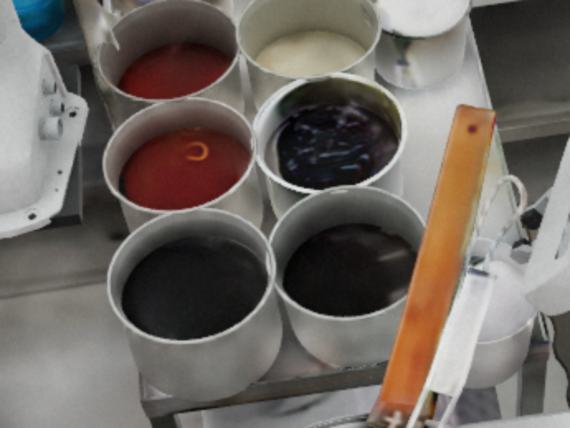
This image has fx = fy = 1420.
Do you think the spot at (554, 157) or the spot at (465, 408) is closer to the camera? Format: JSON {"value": "spot at (465, 408)"}
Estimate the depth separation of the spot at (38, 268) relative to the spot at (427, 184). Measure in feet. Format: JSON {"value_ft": 3.1}
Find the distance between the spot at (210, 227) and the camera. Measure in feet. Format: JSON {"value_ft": 4.6}
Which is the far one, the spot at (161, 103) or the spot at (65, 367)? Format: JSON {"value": "spot at (65, 367)"}
